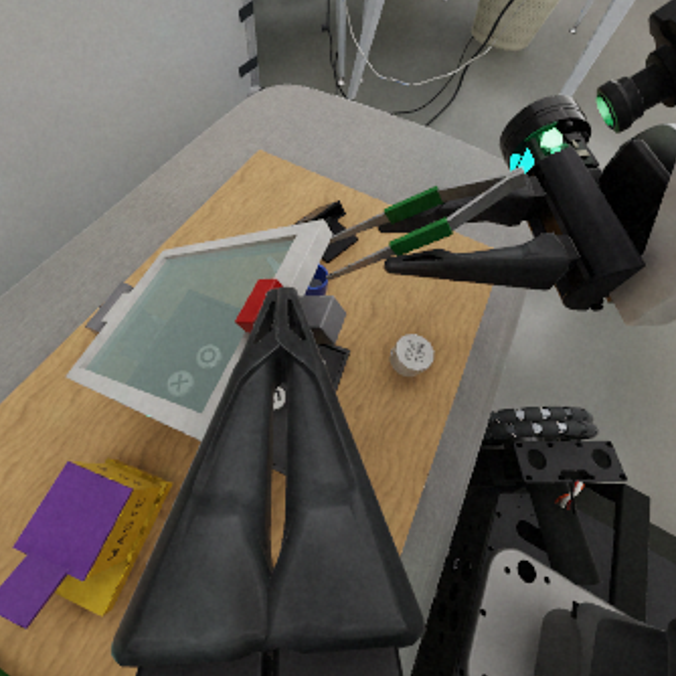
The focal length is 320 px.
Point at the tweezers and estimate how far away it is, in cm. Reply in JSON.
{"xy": [500, 185], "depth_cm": 13.7}
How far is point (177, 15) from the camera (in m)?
0.530
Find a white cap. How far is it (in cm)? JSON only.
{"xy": [411, 351], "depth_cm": 27.2}
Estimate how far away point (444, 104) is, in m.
1.185
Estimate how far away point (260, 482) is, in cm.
5.3
